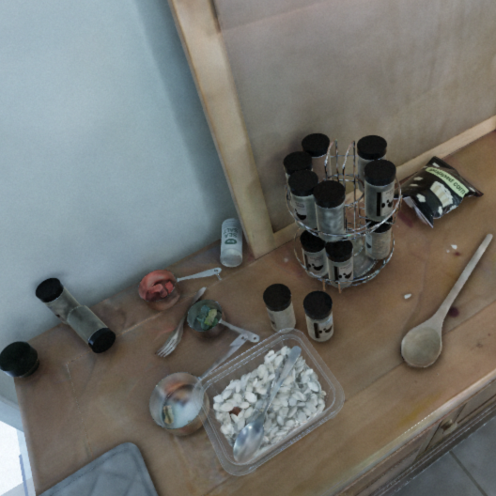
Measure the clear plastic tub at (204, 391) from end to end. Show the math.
Real size ≈ 18.5 cm
Endpoints: (209, 437), (323, 361)
Size in pixels = √((323 - 209)² + (437 - 361)²) = 137 px
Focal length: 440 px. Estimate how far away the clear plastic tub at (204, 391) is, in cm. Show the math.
Depth = focal length · real size / size in pixels = 440 · 18.5 / 137 = 59.4 cm
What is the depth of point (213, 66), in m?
0.570
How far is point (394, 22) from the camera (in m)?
0.670
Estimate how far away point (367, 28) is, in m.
0.654
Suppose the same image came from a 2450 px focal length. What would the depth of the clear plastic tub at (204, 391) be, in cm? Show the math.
Depth = focal length · real size / size in pixels = 2450 · 18.5 / 137 = 330.8 cm
